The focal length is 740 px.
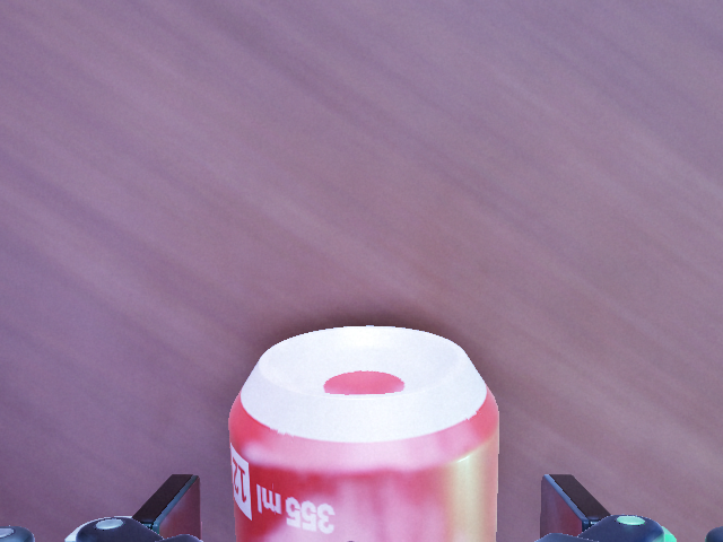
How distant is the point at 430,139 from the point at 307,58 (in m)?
0.039

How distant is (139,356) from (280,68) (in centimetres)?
9.0

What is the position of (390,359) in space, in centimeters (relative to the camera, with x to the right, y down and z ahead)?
(0.8, 2.3, 19.3)

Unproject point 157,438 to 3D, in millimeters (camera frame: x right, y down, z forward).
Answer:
(-60, 49, 219)

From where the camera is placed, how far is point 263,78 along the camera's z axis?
19.5cm

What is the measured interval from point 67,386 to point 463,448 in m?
0.121

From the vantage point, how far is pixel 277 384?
16.3 centimetres

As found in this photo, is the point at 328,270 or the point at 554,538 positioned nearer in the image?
the point at 554,538

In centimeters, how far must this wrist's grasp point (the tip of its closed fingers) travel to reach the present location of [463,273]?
6.5

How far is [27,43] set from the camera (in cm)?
19.3

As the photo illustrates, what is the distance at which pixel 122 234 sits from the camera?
20.5 cm

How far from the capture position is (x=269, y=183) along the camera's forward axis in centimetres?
20.1

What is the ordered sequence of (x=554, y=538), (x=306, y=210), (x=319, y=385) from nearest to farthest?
1. (x=554, y=538)
2. (x=319, y=385)
3. (x=306, y=210)

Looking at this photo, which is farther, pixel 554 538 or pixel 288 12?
pixel 288 12

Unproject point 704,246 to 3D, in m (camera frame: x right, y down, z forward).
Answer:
(0.096, -0.007, 0.205)

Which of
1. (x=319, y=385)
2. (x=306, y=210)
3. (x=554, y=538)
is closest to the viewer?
(x=554, y=538)

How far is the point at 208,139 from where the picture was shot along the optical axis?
19.9 centimetres

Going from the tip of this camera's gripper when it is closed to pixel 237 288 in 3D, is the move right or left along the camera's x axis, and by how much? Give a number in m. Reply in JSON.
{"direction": "left", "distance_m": 0.038}

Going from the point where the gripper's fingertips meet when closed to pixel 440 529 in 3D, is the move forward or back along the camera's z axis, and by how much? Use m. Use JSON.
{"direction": "back", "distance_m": 0.041}

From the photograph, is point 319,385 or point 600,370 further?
point 600,370

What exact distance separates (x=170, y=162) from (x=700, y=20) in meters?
0.145

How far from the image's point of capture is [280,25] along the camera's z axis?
0.629 ft

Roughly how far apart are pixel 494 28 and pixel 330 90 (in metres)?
0.046

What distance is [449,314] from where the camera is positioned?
21.0 centimetres

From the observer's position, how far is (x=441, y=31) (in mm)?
192

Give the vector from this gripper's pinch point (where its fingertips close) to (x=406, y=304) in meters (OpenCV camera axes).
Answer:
(0.009, -0.051, 0.011)

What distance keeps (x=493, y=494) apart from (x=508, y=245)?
6.8 cm
